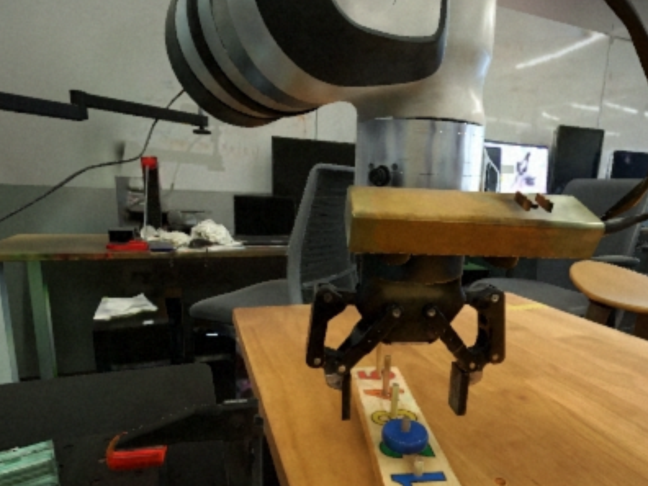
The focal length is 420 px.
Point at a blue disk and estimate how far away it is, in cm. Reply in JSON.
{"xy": [405, 442], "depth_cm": 32.6}
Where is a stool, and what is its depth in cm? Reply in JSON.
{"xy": [589, 279], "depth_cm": 91.7}
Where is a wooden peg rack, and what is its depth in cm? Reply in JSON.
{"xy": [409, 475], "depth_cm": 30.5}
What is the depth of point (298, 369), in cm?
50.4
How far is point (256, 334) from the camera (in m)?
0.613
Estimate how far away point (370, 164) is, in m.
0.269
